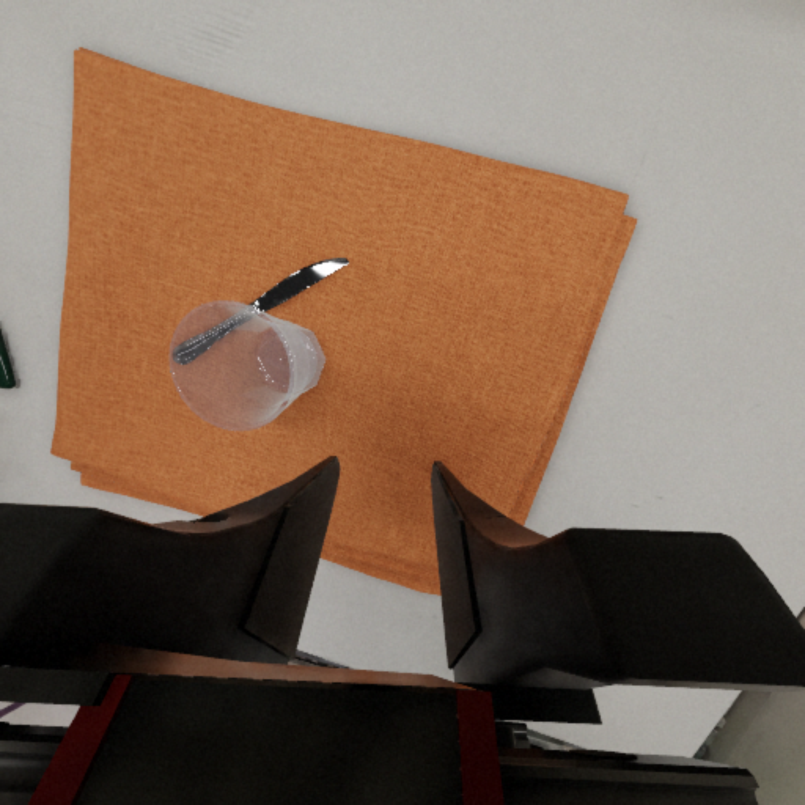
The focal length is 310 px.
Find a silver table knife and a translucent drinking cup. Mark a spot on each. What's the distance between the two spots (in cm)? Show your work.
Silver table knife: at (280, 291), depth ≈ 27.2 cm
Translucent drinking cup: at (228, 352), depth ≈ 24.6 cm
Gap in the image plane ≈ 6.5 cm
Depth gap = 27.2 − 24.6 = 2.6 cm
Total distance = √(gap in the image plane² + depth gap²) = √(6.5² + 2.6²) = 7.0 cm
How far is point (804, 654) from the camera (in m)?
0.028
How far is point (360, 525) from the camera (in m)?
0.307
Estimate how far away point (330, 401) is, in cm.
29.3
